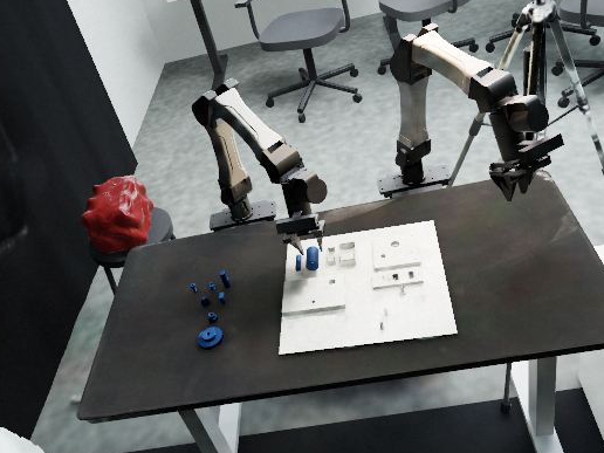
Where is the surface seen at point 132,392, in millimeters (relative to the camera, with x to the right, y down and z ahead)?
(-379, 372, 1370)

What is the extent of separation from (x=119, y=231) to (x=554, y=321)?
1.54m

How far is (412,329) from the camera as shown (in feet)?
4.35

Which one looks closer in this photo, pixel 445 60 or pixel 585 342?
pixel 585 342

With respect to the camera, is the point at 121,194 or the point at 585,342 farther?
the point at 121,194

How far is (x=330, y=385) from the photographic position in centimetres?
128.4

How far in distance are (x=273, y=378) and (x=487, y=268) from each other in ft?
1.80

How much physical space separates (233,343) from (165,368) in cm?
16.5

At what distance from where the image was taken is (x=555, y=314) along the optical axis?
128.2 centimetres

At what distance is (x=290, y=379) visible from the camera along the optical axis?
1.30 m

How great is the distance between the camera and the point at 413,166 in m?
1.69

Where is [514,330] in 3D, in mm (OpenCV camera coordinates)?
(435, 214, 1272)

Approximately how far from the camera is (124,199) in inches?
88.55

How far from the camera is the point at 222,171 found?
1660 mm

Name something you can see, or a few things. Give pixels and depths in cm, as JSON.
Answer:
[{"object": "large blue gear", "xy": [210, 342], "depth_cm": 142.4}, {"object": "light stand", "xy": [544, 6], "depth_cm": 159.1}, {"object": "white task board", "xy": [392, 281], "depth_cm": 144.0}]

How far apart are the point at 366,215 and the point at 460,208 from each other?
9.66 inches

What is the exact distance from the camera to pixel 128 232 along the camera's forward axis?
7.370ft

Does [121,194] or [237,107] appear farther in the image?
[121,194]
